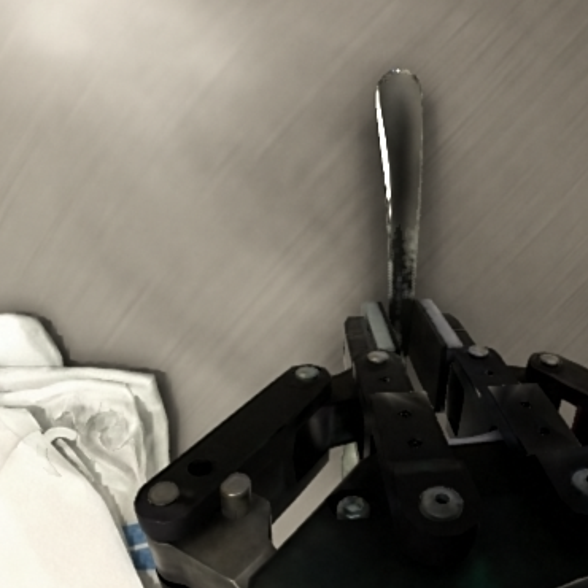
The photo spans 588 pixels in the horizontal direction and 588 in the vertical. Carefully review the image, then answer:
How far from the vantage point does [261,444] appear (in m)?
0.093

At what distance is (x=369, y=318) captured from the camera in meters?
0.147

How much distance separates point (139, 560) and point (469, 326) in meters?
0.175

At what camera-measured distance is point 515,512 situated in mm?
73

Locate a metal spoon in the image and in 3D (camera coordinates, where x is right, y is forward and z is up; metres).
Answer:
[406,100], at (0.033, 0.139, 0.058)

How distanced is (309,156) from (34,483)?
0.170 meters

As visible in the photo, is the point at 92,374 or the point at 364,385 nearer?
the point at 364,385

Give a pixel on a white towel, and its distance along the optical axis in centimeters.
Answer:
[21, 469], 17.6 centimeters

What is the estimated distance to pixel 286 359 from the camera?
19.2cm

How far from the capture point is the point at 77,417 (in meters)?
0.173

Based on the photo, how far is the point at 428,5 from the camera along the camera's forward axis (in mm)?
143

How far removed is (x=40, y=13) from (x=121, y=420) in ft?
0.506

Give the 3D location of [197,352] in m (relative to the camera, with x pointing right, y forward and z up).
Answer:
(-0.037, 0.189, -0.022)

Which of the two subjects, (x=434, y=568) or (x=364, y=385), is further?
(x=364, y=385)

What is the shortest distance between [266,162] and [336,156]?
0.077ft

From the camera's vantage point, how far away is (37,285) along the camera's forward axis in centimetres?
17.7

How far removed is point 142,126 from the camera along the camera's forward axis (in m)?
0.157

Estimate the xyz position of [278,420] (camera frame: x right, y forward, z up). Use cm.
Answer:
(-0.3, 10.0, -2.6)

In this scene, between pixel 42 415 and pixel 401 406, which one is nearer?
pixel 401 406
